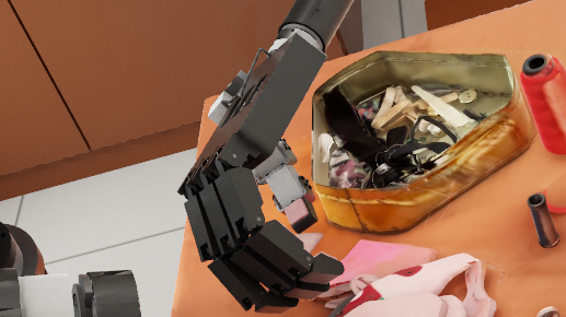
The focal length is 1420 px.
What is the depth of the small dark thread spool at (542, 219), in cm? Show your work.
Actual span: about 5.7 cm
Endpoints: (535, 193), (551, 248)
Span in the image = sqrt((551 - 535)^2 + (248 - 193)^2) = 57 px
Distance from the camera = focal length * actual span / span in the image = 1420 * 5.7 / 57 = 142.0 cm
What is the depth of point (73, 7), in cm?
287.0
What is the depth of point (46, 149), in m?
3.086
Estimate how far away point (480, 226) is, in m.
1.425
